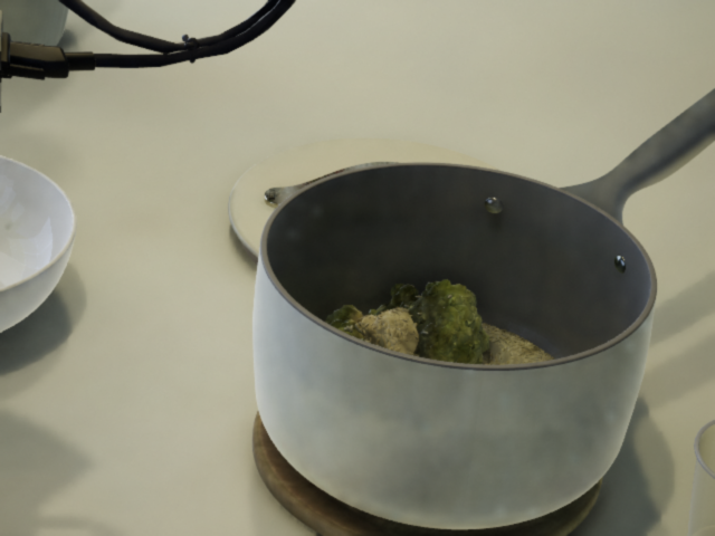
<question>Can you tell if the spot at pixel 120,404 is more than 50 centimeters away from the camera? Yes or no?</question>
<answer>Yes</answer>
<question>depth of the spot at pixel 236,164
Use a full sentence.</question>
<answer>Along the camera's viewing axis, the spot at pixel 236,164 is 127 centimeters out.</answer>
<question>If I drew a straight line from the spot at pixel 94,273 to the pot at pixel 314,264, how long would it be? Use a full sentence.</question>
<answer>The Euclidean distance from the spot at pixel 94,273 to the pot at pixel 314,264 measures 17 centimeters.</answer>
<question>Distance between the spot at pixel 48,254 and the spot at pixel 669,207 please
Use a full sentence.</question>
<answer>The Euclidean distance from the spot at pixel 48,254 to the spot at pixel 669,207 measures 42 centimeters.</answer>
